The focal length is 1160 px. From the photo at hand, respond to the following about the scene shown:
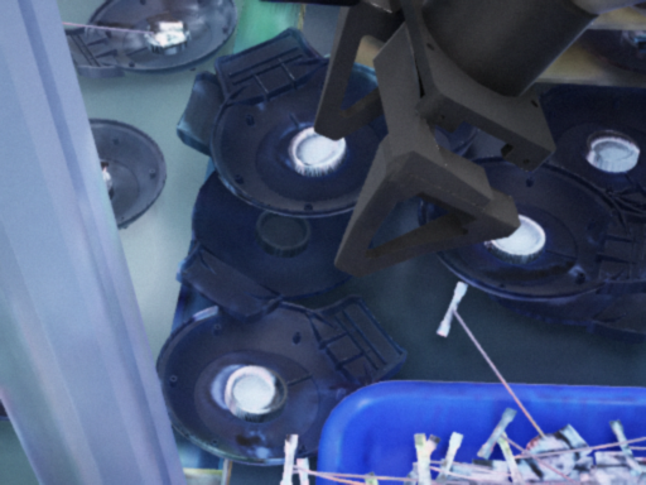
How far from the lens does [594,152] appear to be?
2.413 feet

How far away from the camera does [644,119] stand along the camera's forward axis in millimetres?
768

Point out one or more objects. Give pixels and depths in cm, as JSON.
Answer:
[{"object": "wired component", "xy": [559, 440], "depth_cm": 59.0}]

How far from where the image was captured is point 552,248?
2.186 ft

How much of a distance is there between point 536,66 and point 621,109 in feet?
1.07

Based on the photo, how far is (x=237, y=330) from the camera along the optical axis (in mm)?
654

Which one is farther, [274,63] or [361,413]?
[274,63]

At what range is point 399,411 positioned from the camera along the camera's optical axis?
1.985 feet

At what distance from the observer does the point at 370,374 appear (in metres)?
0.63

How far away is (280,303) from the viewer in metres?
0.66

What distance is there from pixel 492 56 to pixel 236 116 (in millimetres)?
263

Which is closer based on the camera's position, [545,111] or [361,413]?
[361,413]

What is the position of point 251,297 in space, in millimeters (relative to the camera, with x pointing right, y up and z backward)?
(-40, -31, -654)

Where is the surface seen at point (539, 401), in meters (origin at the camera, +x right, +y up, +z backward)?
(0.111, -0.081, -0.597)

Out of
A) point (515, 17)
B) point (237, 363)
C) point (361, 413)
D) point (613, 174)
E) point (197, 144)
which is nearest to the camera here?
point (515, 17)

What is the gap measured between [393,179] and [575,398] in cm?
20.8

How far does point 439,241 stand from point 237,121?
241 mm

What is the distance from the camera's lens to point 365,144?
680 mm
